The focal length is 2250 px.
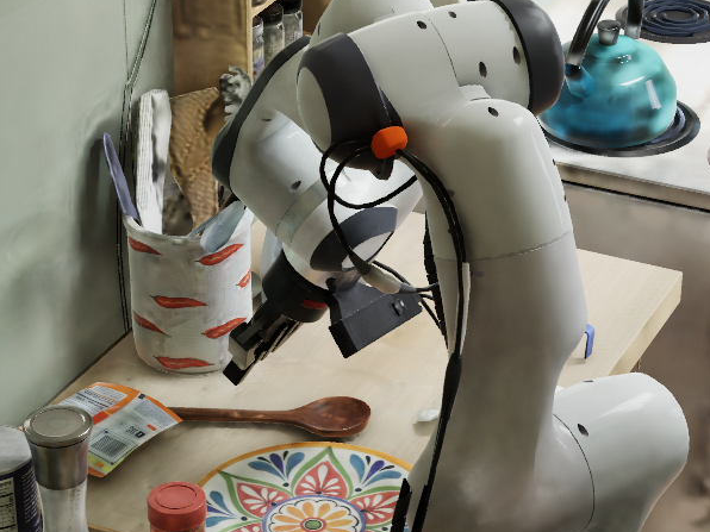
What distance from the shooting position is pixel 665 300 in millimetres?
2674

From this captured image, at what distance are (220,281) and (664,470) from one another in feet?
2.595

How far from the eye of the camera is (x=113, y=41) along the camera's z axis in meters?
2.436

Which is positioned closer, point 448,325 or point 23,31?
point 448,325

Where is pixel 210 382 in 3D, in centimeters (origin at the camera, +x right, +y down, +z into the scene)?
(-16.1, 13.0, 249.7)

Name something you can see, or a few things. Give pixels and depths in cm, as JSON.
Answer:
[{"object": "blue kettle", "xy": [602, 72], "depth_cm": 297.8}, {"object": "wooden spoon", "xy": [334, 410], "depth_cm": 243.2}]

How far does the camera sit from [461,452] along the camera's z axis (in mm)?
1710

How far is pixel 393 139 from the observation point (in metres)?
1.705

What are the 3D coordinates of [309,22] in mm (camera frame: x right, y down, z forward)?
(-58, -307, 2836)

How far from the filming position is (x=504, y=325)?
5.583ft

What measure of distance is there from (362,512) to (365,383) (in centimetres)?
25.6

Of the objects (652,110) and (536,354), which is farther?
(652,110)

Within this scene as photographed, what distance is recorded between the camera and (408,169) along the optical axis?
2163mm

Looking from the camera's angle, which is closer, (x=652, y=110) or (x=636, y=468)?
(x=636, y=468)

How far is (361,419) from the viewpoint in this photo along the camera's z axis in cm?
241.6

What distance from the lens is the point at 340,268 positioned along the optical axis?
2.143 meters

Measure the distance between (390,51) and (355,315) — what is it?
549mm

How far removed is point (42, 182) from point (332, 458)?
42.1cm
